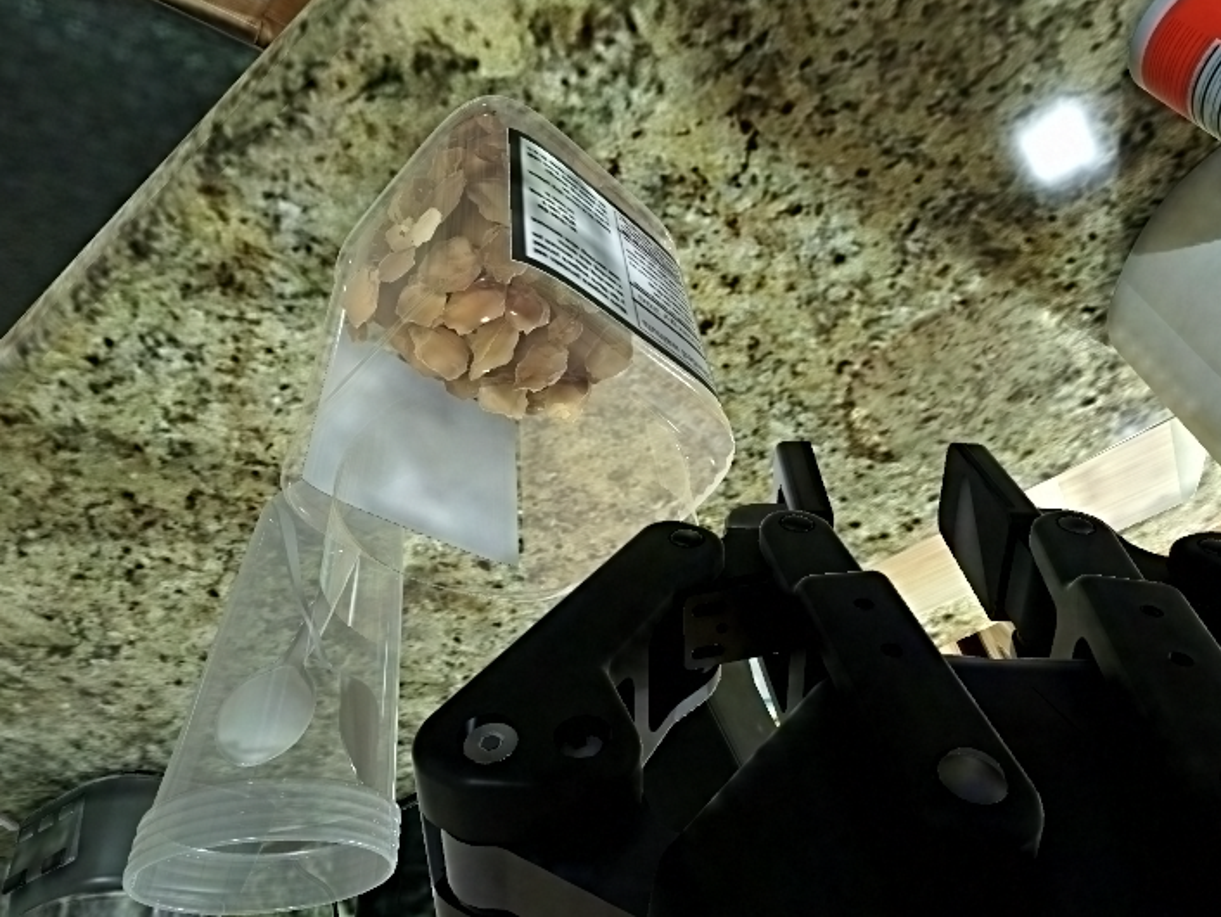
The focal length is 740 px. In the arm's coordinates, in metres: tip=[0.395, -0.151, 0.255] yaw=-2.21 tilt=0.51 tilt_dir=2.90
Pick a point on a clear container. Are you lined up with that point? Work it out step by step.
Clear container: at (443, 395)
Where the gripper would land: (705, 114)
Offset right in the image ≈ -0.097 m
Offset up in the image ≈ 0.000 m
Image right, in the arm's axes = (cos(yaw), sin(yaw)) = (cos(-2.21), sin(-2.21)) = (-0.597, -0.803)
Image up, in the arm's axes = (-sin(yaw), cos(yaw)) = (0.803, -0.597)
Move = offset right × image right + offset up × image up = -0.097 × (-0.597, -0.803) + 0.000 × (0.803, -0.597) = (0.058, 0.078) m
Target = tip + move = (0.395, -0.151) + (0.058, 0.078) = (0.453, -0.073) m
Distance to move = √(0.058² + 0.078²) = 0.097 m
Lined up (within 0.02 m)? 0.097 ≥ 0.02, so no
